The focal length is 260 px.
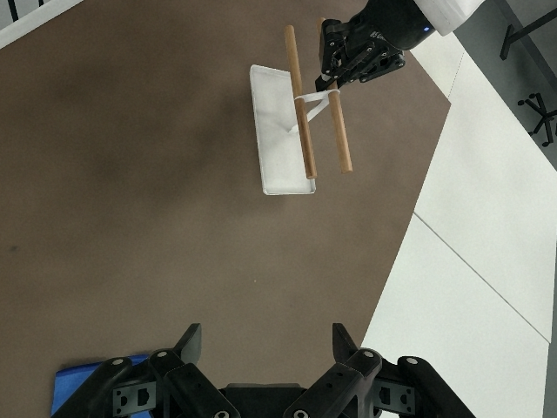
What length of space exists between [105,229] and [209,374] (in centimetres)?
28.0

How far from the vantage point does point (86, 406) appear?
0.292 feet

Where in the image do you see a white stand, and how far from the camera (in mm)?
(297,168), 482 mm

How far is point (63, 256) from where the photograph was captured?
351mm

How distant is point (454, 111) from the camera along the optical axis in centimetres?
89.8

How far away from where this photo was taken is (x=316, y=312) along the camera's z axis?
51.7 centimetres

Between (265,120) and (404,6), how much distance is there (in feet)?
0.879

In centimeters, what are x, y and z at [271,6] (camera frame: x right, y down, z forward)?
(-1.8, -46.4, 58.9)

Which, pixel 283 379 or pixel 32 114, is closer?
pixel 32 114

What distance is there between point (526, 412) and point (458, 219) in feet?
1.999

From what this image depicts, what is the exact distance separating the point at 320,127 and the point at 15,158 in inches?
21.23

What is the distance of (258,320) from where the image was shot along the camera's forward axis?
1.513ft

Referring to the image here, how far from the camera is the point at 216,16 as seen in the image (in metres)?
0.519

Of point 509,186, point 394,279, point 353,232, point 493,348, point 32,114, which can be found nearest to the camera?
point 32,114

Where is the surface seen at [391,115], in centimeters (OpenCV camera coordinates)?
(31.5, -26.1, 72.6)

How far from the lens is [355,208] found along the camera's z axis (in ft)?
1.995

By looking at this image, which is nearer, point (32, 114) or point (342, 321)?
point (32, 114)

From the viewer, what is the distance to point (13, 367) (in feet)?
1.025
